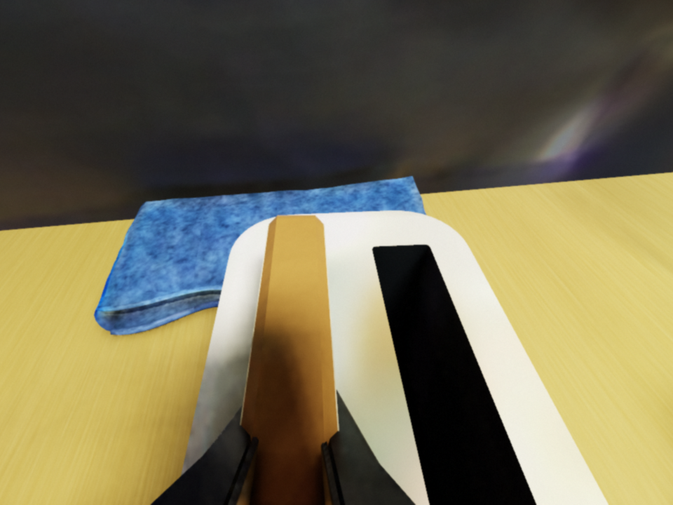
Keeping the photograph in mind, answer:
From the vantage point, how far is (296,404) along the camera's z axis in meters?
0.067

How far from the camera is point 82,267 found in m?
0.374

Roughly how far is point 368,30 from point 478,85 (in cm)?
17.8

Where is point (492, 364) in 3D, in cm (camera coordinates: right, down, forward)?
(5.4, 3.9, 12.3)

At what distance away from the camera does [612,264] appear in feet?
1.317

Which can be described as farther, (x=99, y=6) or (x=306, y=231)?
(x=99, y=6)

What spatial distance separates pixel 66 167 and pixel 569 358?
57.1 cm

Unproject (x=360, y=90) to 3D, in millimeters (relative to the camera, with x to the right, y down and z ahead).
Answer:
(23, -173, 355)

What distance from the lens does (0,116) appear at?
0.898 feet

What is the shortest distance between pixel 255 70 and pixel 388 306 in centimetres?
24.7

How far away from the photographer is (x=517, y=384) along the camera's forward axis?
0.118m

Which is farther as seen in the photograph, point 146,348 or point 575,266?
point 575,266

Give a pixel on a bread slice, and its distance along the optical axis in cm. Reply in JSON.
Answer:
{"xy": [286, 460], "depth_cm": 6.0}

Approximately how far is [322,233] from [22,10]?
0.295 meters

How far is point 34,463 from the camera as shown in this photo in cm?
22.7

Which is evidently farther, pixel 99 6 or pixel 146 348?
pixel 146 348

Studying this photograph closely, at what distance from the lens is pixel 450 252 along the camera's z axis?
6.43 inches

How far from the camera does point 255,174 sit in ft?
1.426
